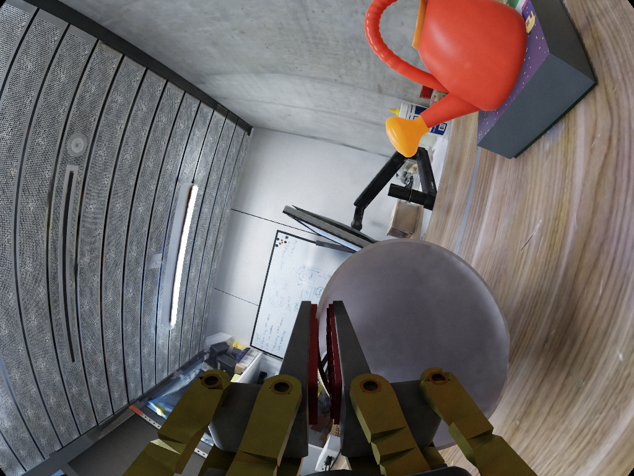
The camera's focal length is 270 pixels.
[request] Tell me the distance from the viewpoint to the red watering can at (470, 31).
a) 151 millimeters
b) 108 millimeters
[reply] a
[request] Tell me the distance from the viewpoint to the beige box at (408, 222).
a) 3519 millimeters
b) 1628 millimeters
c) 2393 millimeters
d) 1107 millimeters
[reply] d
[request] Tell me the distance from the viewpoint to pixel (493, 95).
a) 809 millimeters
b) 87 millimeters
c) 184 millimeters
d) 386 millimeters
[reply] c
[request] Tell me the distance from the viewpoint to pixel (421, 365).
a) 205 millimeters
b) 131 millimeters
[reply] a
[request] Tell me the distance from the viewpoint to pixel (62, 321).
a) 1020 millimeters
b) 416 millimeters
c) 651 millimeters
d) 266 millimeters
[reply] a
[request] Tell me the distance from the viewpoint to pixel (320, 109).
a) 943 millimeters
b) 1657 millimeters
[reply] b
